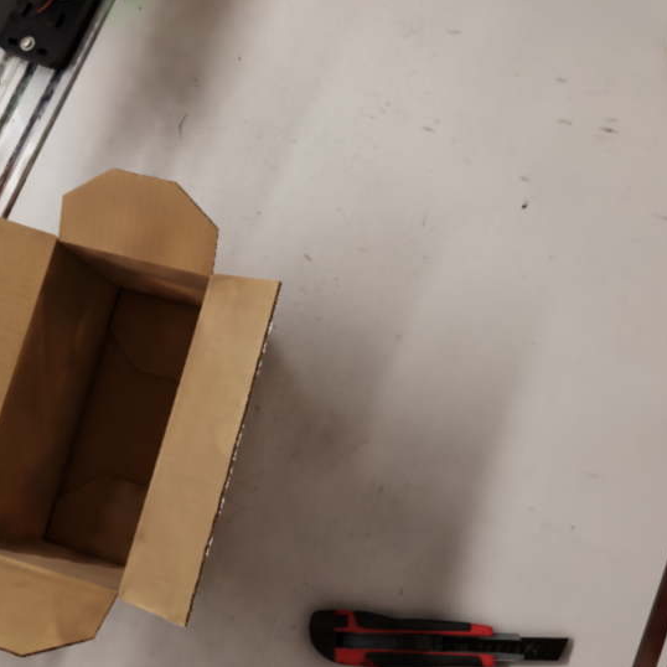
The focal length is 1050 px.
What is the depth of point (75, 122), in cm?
101.7
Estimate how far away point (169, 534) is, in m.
0.702
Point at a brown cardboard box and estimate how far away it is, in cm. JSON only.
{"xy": [119, 321], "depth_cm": 93.4}
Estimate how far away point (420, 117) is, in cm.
94.9
